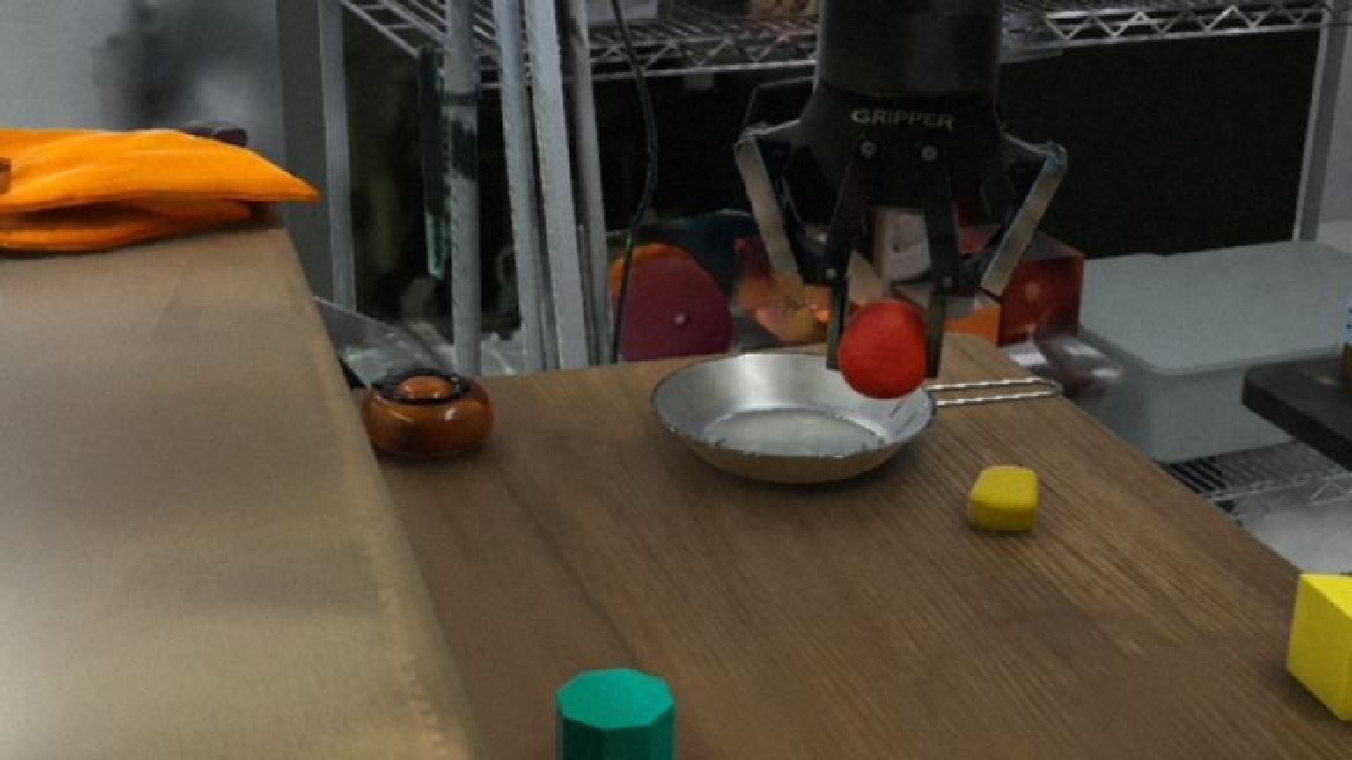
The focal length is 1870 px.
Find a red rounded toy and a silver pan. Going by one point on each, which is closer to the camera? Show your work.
Red rounded toy: pixel (877, 370), depth: about 79.2 cm
Silver pan: pixel (754, 426), depth: about 92.7 cm
Compare the depths: 79.2 < 92.7
Answer: red rounded toy
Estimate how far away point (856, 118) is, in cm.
76.9
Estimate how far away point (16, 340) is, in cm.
66.0
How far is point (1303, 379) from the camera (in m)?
0.99
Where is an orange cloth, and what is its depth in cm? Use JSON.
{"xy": [146, 196], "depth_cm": 76.0}
